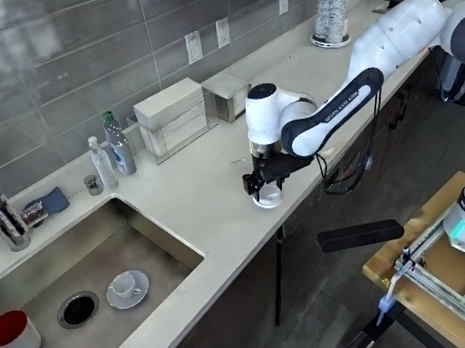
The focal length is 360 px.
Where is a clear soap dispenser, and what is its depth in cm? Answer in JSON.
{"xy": [103, 162], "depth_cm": 108.0}
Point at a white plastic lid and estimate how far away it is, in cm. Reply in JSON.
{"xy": [272, 197], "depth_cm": 104.4}
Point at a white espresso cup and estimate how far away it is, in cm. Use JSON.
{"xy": [127, 285], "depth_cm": 107.2}
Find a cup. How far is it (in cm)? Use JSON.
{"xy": [8, 336], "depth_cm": 93.6}
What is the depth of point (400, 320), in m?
1.563
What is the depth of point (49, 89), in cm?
96.3
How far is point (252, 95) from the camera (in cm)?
82.1
